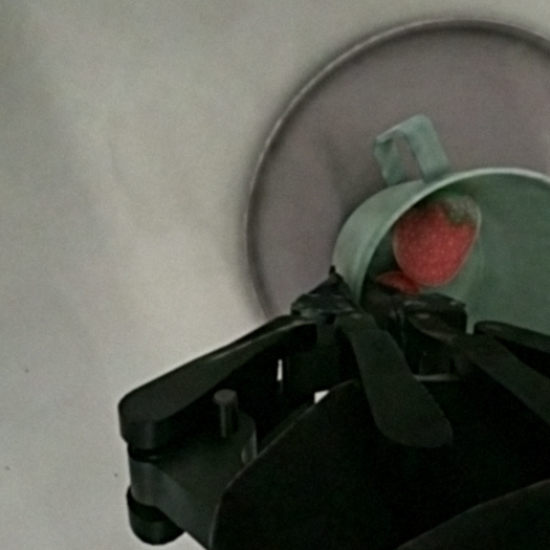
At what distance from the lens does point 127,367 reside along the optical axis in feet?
0.928

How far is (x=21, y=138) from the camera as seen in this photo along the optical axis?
0.776ft

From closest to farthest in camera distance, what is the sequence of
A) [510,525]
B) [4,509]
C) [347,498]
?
[510,525]
[347,498]
[4,509]

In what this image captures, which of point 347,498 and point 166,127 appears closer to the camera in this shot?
point 347,498

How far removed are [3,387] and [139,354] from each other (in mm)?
110

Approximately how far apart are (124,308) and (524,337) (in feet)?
0.814

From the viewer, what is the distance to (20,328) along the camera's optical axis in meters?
0.274

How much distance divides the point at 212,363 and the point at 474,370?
0.055m

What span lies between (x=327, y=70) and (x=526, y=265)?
167mm

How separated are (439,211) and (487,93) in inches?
4.06

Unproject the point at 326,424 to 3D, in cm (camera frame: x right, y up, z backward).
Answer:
(0.9, -2.6, -6.6)

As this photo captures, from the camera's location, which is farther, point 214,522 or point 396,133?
point 396,133

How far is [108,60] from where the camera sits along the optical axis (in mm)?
224

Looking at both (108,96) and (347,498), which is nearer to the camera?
(347,498)

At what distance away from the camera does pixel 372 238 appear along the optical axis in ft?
0.523

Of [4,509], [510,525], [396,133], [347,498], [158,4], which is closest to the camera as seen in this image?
[510,525]

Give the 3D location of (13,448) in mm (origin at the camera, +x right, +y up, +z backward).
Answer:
(-211, -139, -302)

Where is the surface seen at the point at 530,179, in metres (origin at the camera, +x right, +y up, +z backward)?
(0.112, 0.042, -0.154)

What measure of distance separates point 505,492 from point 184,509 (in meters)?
0.049

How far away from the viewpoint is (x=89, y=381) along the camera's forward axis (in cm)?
28.6

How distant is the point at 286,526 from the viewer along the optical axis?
47 millimetres

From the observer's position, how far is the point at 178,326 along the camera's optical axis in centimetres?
27.4

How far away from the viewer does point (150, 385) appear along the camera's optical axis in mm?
77
